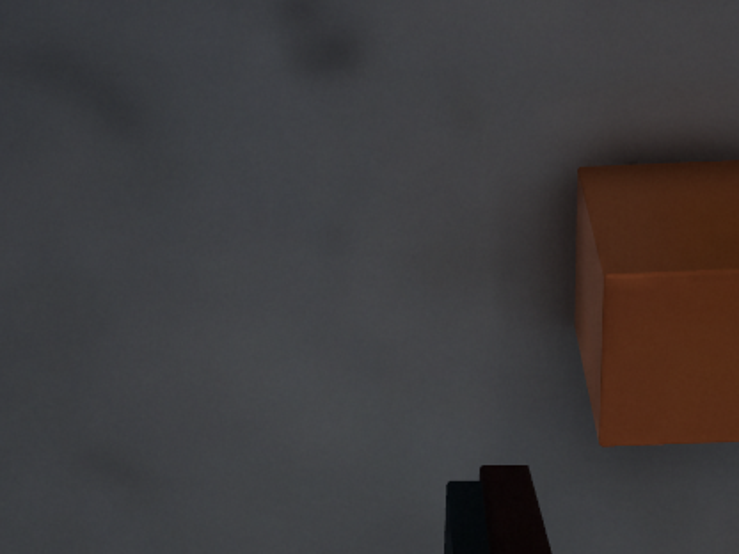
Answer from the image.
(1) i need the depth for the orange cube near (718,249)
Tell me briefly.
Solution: The orange cube near (718,249) sits about 22.4 centimetres away.
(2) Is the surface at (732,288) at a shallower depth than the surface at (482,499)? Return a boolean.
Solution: false
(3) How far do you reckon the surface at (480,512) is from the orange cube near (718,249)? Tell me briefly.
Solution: 8.5 centimetres
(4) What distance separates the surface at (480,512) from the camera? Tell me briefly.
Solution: Roughly 15.0 centimetres from the viewpoint.
